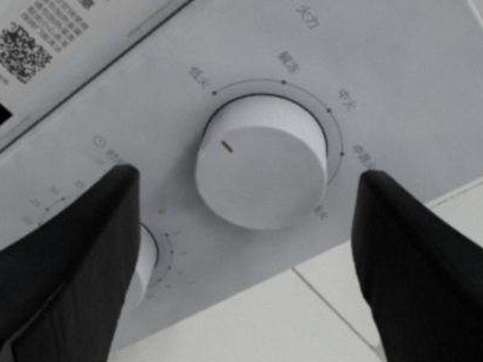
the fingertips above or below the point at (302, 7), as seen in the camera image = below
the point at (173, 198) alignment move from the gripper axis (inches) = 1.0 left, 0.9 down
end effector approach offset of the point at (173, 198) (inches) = 1.5
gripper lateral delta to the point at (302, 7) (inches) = 0.6 right
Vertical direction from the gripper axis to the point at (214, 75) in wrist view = up
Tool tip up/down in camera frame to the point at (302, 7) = up
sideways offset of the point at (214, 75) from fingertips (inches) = 0.4 left
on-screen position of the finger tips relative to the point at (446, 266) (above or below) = above
